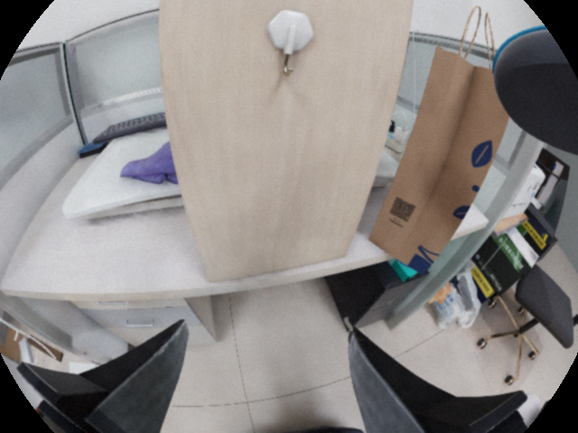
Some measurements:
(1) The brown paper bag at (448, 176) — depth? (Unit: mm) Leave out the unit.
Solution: 218
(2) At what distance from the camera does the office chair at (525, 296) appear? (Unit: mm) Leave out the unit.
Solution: 608
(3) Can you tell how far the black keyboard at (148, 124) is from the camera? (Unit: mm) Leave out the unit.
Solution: 486
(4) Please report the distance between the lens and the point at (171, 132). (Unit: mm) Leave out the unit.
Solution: 140
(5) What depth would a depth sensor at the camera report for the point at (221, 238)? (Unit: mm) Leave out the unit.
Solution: 225
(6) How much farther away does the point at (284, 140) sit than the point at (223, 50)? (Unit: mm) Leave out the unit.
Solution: 60
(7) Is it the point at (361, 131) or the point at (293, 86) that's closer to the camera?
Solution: point at (293, 86)
